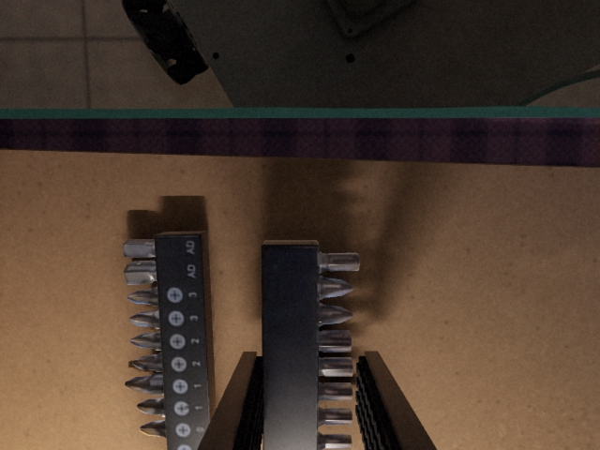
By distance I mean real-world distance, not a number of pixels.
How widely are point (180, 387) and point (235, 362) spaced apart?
0.84 inches

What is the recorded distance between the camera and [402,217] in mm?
130

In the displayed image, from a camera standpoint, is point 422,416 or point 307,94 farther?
point 307,94

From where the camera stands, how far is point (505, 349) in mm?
135

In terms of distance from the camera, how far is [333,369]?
10.6 cm

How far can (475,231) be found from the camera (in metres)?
0.130

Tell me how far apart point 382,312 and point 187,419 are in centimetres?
8.2

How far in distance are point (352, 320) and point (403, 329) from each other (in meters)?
0.020

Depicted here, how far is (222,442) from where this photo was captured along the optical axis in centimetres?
7.2

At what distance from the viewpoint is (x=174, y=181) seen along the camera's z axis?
0.423 ft

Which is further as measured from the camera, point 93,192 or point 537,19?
point 537,19

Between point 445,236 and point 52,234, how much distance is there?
5.83 inches

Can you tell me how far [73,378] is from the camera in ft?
0.450

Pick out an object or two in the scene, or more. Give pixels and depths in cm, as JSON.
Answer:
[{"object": "plain black bit strip", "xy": [289, 376], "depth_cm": 10.4}, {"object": "labelled black bit strip", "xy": [197, 371], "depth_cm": 12.6}]

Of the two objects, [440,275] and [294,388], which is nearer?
[294,388]

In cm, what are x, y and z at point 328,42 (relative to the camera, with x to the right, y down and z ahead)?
(4.1, -26.4, 50.3)

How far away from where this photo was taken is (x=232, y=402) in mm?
86

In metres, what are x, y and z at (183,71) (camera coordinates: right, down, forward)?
(-0.234, -0.307, 0.696)
